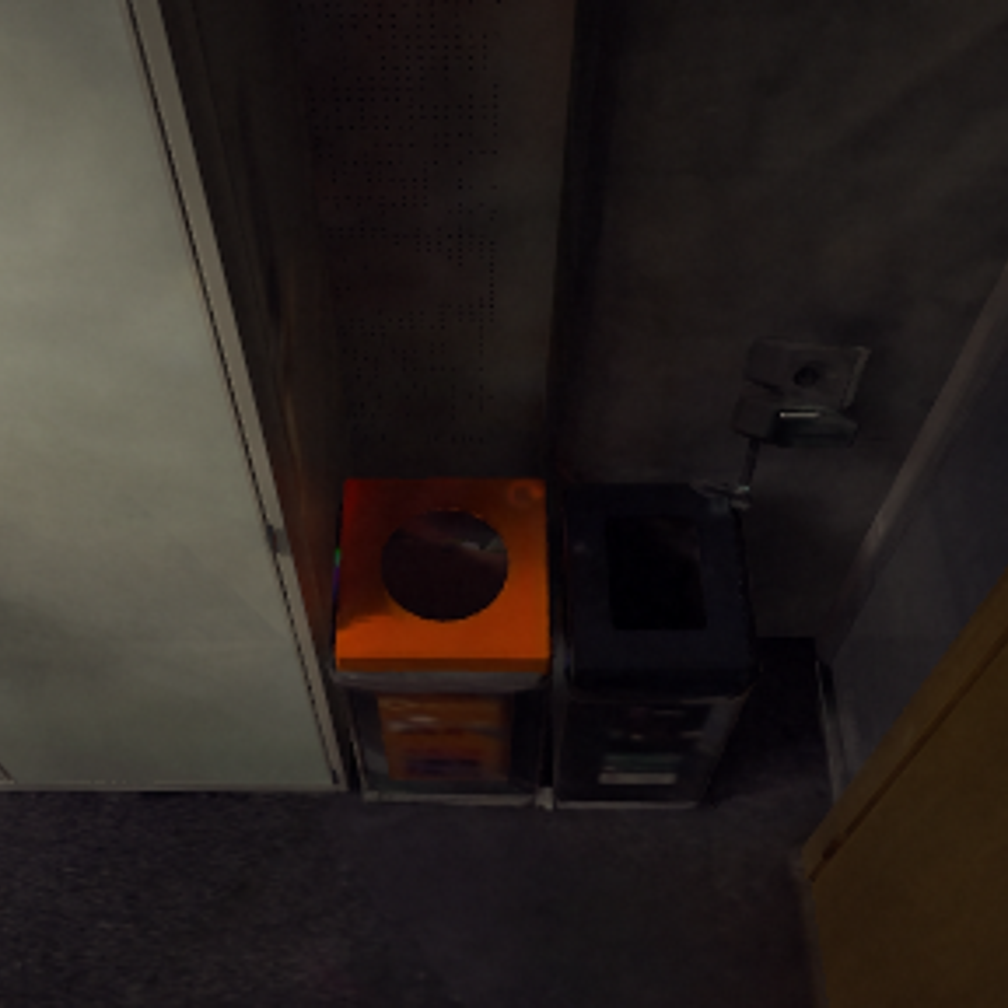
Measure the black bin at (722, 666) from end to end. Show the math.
Physical size ≈ 26.6 cm
Edges: (567, 584), (741, 584)
Size in pixels = 741 − 567 = 174 px
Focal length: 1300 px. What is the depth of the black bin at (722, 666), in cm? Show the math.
Distance from the camera = focal length × physical size / size in pixels = 1300 × 26.6 / 174 = 198.7 cm
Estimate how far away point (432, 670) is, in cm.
198.0
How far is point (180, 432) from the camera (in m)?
1.493
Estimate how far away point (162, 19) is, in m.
1.009
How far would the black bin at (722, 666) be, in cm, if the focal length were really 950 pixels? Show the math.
Distance from the camera = focal length × physical size / size in pixels = 950 × 26.6 / 174 = 145.2 cm
